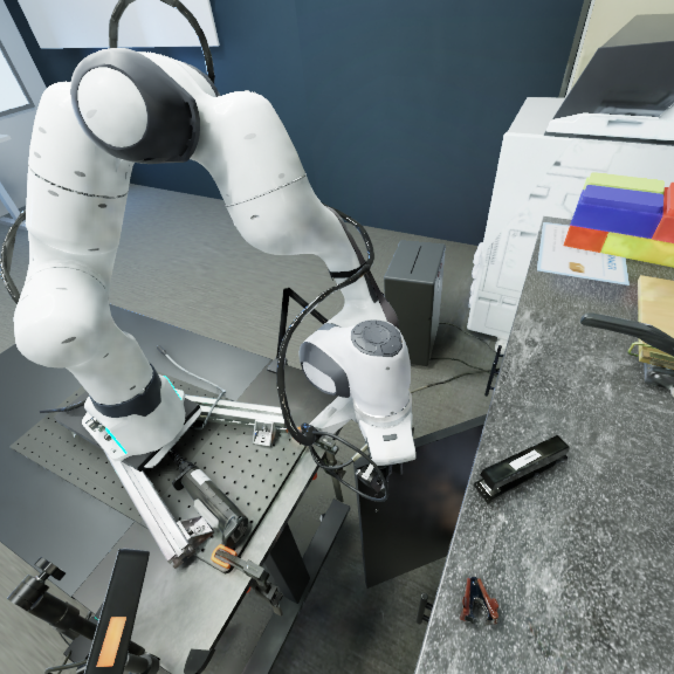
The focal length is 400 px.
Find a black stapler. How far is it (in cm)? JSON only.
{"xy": [528, 466], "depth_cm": 62.9}
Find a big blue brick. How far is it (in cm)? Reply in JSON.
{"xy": [614, 205], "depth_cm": 104.4}
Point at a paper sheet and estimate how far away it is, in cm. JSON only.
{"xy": [616, 272], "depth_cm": 105.8}
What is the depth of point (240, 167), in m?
0.459
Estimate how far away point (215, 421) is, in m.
0.899
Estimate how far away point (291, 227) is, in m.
0.496
